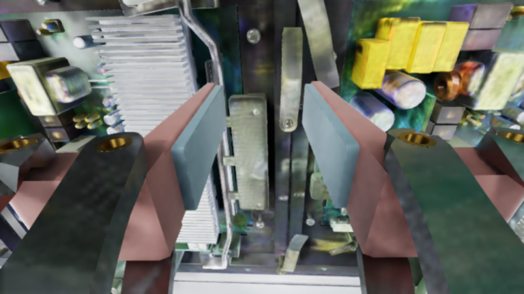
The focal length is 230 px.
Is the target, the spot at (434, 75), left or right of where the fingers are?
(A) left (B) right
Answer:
B
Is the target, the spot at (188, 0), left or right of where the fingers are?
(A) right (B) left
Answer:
B
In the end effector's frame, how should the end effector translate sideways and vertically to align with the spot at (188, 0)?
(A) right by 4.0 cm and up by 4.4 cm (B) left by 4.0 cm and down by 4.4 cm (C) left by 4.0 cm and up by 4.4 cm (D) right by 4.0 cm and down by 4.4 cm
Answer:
C
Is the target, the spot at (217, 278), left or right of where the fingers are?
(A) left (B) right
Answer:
A
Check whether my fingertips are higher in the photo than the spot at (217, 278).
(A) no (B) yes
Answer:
B
